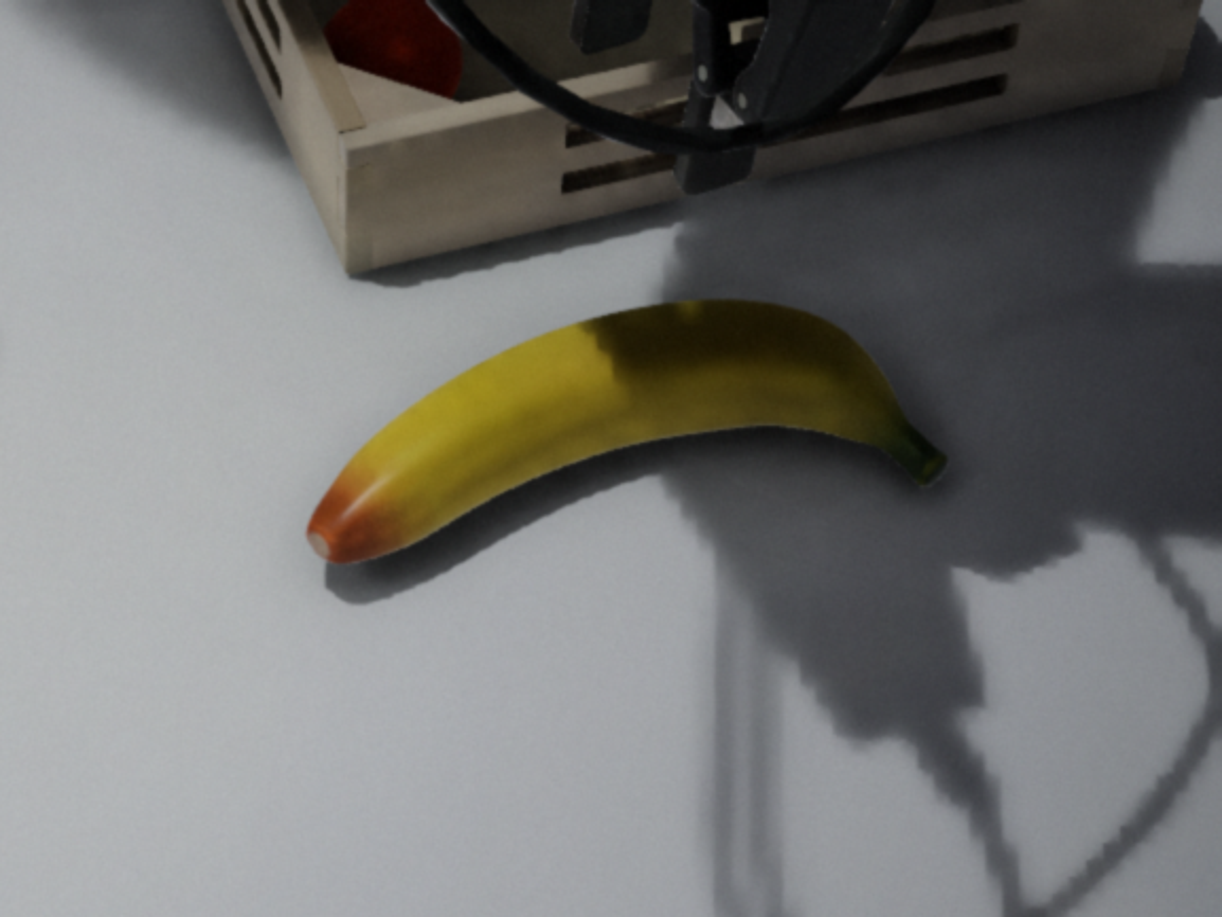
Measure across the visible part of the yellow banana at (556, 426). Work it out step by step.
Real span: about 15.6 cm
Opposite edges: (353, 453), (889, 382)
Apparent span = sqrt((889 - 353)^2 + (453 - 382)^2) = 541 px
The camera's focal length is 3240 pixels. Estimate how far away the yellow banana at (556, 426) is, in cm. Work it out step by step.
Depth = focal length * real span / apparent span = 3240 * 15.6 / 541 = 93.4 cm
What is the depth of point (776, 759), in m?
0.87
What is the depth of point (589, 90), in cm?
94.1
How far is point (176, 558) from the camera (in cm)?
90.1
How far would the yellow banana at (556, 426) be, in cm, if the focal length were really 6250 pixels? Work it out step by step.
Depth = focal length * real span / apparent span = 6250 * 15.6 / 541 = 180.2 cm
